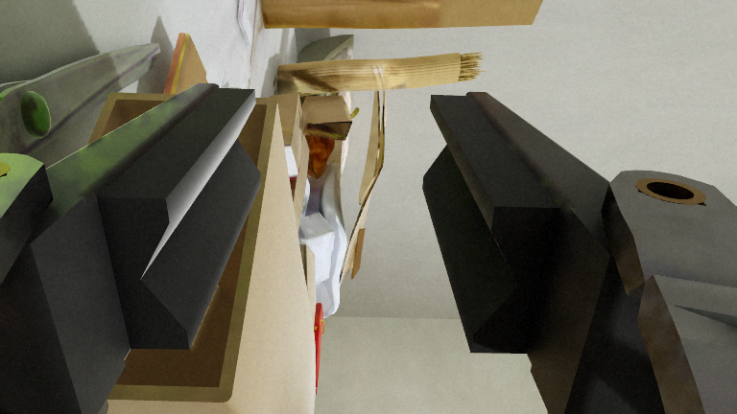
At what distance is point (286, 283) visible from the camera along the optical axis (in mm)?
188

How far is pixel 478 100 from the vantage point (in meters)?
0.097

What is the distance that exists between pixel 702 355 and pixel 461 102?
0.078 m

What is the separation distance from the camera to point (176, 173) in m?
0.061

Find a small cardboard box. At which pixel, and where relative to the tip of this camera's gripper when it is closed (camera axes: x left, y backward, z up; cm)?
(332,121), offset (3.6, -46.1, 8.4)

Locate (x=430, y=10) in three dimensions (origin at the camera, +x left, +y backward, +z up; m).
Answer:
(-0.066, -0.526, 0.209)

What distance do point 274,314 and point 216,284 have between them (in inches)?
3.47

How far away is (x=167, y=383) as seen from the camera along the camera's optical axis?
0.656ft

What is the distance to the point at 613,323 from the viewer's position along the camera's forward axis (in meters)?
0.048

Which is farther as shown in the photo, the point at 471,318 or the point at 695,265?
the point at 471,318

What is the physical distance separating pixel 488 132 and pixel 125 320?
6.0cm

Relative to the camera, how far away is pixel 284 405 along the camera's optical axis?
195 mm

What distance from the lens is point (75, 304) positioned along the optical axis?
5.1 cm

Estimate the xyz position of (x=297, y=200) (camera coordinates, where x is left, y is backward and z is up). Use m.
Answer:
(0.090, -0.627, 0.008)

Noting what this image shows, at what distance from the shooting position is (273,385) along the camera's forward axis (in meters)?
0.164

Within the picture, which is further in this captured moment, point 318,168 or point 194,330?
point 318,168

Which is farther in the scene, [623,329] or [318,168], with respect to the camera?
[318,168]

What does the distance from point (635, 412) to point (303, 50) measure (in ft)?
3.096
